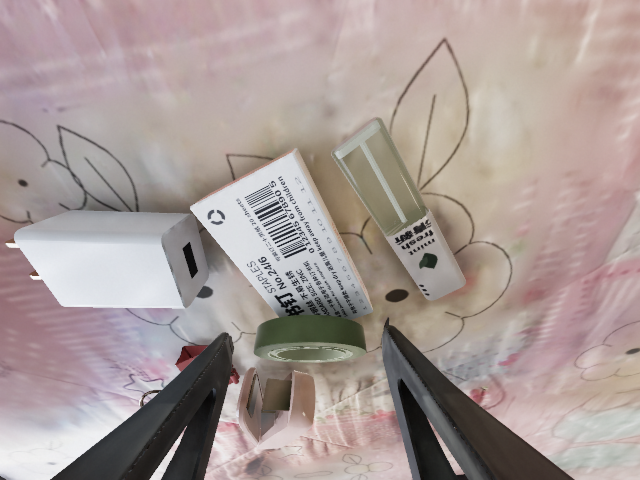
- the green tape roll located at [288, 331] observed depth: 77 mm
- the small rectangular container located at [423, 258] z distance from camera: 82 mm
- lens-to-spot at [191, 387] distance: 63 mm
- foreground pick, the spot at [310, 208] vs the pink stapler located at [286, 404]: the spot at [310, 208]
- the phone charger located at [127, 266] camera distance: 67 mm
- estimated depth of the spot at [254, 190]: 63 mm
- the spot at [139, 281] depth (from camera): 70 mm
